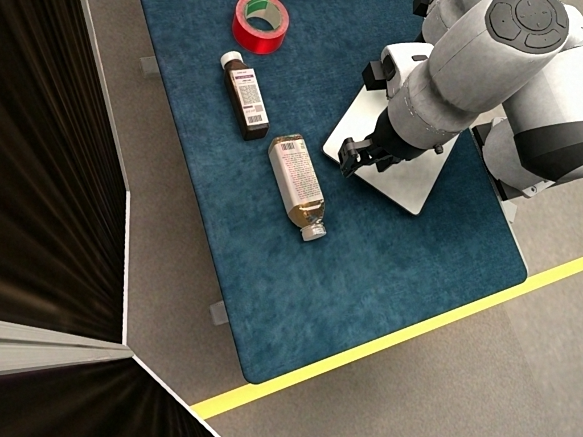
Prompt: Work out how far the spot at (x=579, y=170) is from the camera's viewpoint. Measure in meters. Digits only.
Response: 0.424

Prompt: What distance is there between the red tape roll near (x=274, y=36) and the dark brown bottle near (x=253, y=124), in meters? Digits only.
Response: 0.190

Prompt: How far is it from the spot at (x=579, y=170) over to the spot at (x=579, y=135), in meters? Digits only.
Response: 0.039

